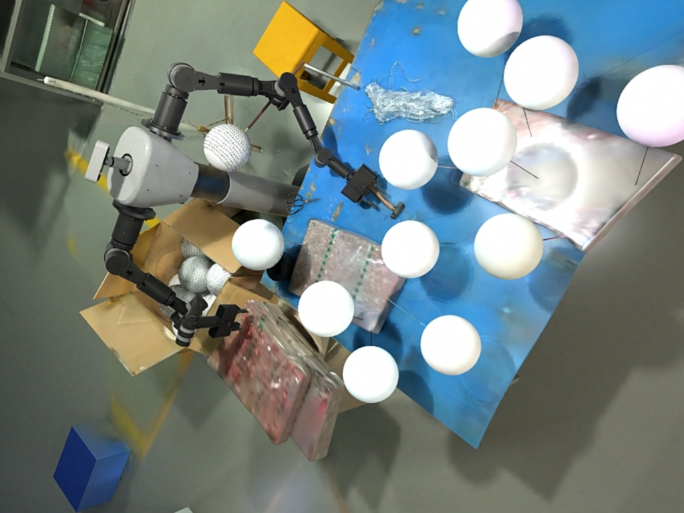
Of the white pole @ <55, 81> and the white ball @ <639, 114>, the shallower in depth is the white ball.
Of the yellow stool @ <280, 46> and the surface at <347, 305>, the shallower in depth is the surface at <347, 305>.
Of the surface at <481, 255> and the surface at <324, 8>, the shallower in depth is the surface at <481, 255>.
Of the surface at <635, 408> and the surface at <583, 27>, the shallower in depth is the surface at <583, 27>.
The z-distance from the camera to the surface at <351, 232> is 2.2 m.
